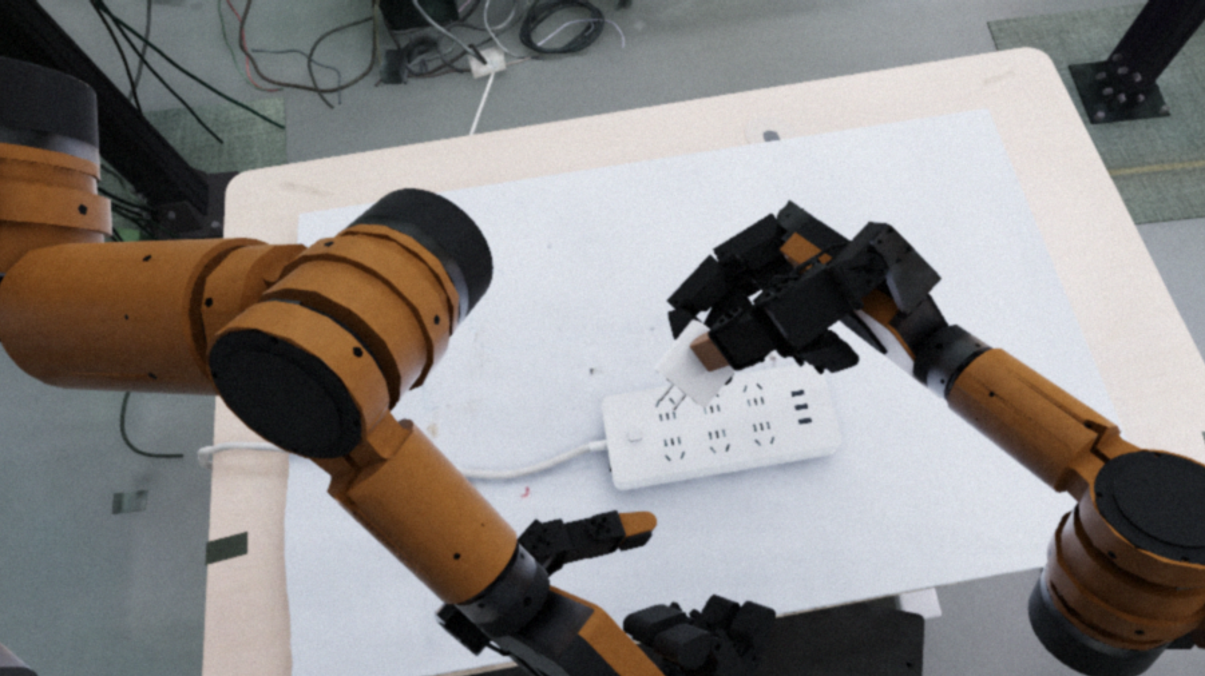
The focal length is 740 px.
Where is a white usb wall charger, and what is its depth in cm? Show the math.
Pixel: (686, 368)
Edge pixels: (667, 351), (718, 391)
Apparent size = sqrt((718 - 667)^2 + (391 - 351)^2) = 65 px
Real size: about 4.8 cm
Distance from the camera = focal length * real size / apparent size = 740 * 4.8 / 65 = 54.6 cm
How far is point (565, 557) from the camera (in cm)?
51.7
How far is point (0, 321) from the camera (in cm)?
39.4
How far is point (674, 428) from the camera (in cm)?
68.2
